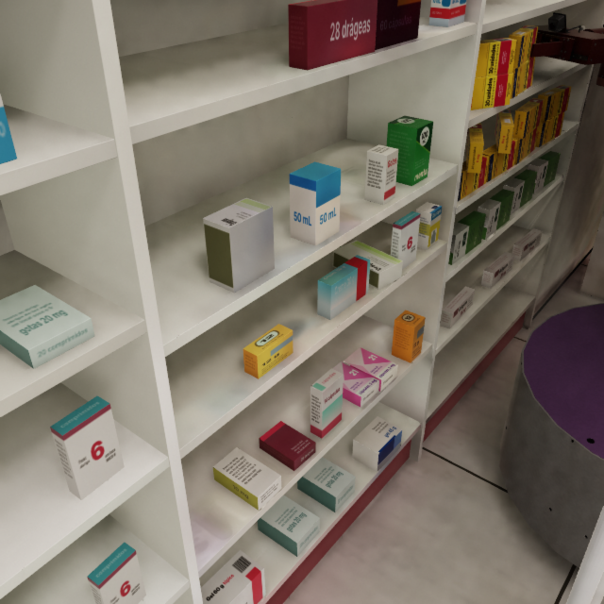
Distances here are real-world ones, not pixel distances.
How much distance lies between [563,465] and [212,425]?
0.646 metres

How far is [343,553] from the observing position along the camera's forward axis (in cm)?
119.5

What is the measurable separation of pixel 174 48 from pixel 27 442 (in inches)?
19.33

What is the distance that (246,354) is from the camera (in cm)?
77.4

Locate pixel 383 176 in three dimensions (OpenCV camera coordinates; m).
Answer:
(0.113, -0.175, 0.861)

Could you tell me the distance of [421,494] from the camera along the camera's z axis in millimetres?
1313

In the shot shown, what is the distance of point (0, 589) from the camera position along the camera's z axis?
546 mm

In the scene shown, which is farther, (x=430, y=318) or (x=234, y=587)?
(x=430, y=318)

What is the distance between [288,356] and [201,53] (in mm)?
388

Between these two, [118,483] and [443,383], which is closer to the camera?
[118,483]

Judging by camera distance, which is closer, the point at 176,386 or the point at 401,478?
the point at 176,386

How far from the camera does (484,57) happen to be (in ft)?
3.298

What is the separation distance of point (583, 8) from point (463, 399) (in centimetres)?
94.3

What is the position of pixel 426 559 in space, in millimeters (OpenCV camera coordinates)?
(237, 491, 1184)

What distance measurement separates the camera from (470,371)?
1487 millimetres

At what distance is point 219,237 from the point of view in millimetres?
659

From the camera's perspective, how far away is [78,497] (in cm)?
62.3
